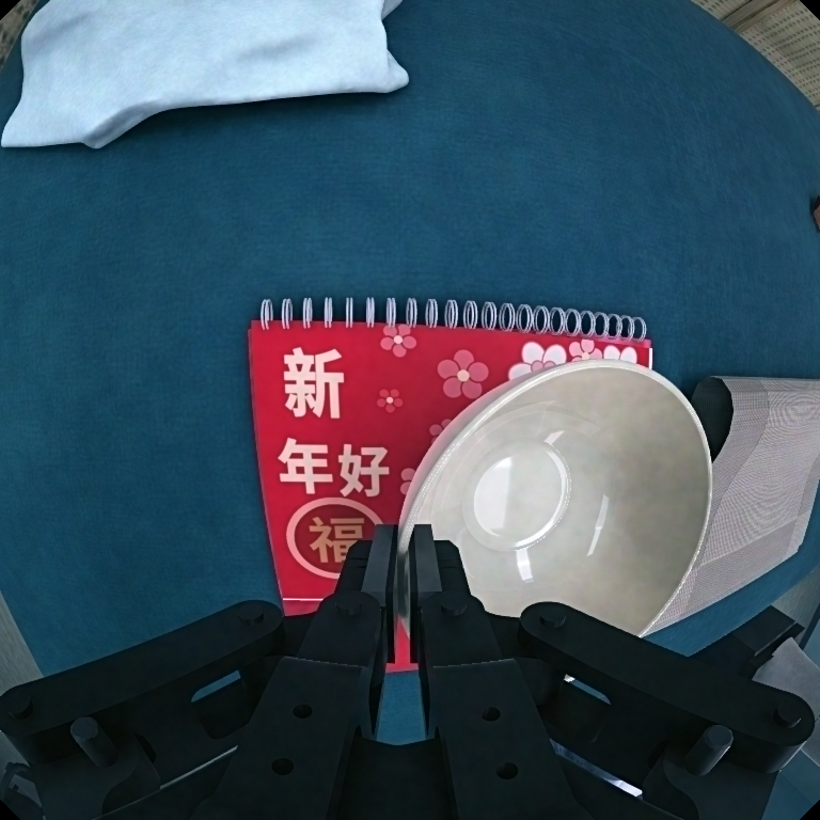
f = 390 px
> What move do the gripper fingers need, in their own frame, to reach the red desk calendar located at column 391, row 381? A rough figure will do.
1 cm to the left, 5 cm up and 7 cm forward.
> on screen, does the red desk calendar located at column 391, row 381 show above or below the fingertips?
Above.
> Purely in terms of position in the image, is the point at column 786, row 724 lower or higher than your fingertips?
Lower.
